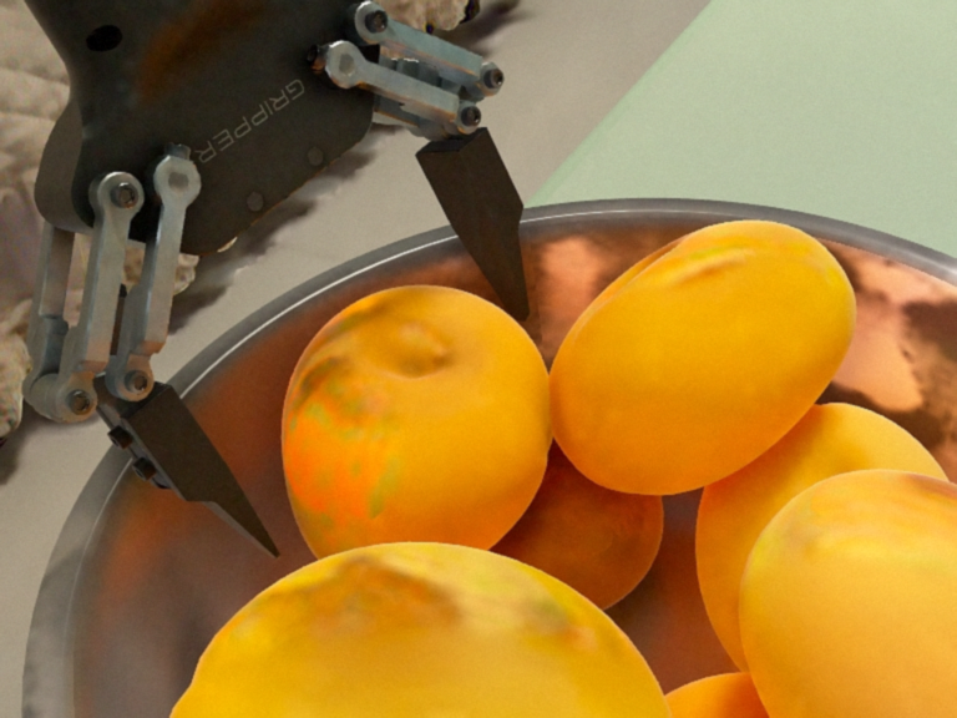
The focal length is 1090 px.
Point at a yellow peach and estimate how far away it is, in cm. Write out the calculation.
Pixel: (452, 380)
Edges: (281, 426), (550, 412)
Span in the image = √((550 - 281)² + (426 - 412)²) = 269 px
True span ≈ 7.1 cm
Depth = focal length · true span / span in the image = 1090 · 7.1 / 269 = 28.8 cm
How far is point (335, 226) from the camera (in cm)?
127.1
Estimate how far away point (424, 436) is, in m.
0.267
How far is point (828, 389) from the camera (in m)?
0.340
